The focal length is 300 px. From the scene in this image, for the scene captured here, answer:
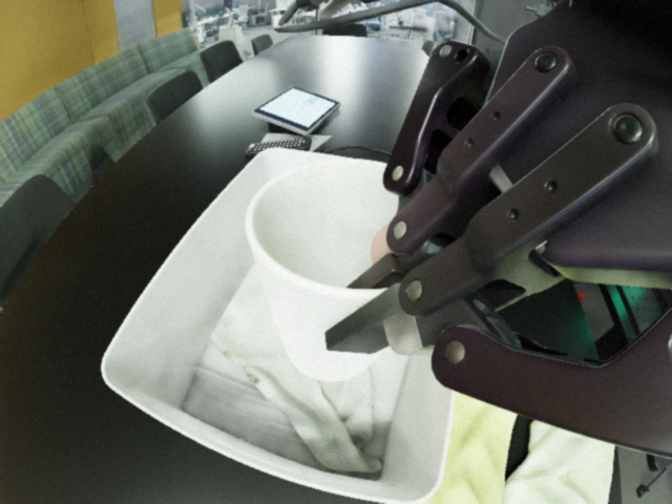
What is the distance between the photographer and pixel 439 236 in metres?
0.083

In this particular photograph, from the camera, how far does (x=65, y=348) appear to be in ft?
1.181

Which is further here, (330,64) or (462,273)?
(330,64)

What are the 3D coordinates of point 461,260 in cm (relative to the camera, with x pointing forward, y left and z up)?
(6.2, -2.7, -0.2)

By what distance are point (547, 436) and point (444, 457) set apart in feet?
0.847

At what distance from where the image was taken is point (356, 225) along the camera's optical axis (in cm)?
16.6

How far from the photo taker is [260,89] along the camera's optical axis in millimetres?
1150

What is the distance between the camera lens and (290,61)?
1.551 metres

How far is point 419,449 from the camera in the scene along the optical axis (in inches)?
8.63

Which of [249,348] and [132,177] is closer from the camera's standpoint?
[249,348]

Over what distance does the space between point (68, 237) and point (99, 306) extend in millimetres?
282

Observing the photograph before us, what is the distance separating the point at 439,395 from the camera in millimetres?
226

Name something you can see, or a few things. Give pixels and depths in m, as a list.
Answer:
- tablet (286, 117): 0.778 m

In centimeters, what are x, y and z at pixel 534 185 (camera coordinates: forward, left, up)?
(4.6, -3.6, 1.2)

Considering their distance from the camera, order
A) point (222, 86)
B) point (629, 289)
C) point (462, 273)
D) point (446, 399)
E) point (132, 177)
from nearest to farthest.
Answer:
point (462, 273) < point (446, 399) < point (629, 289) < point (132, 177) < point (222, 86)

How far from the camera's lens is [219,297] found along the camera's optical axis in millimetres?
407

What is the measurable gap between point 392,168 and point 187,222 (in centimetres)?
58.0

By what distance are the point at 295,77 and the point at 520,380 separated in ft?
5.005
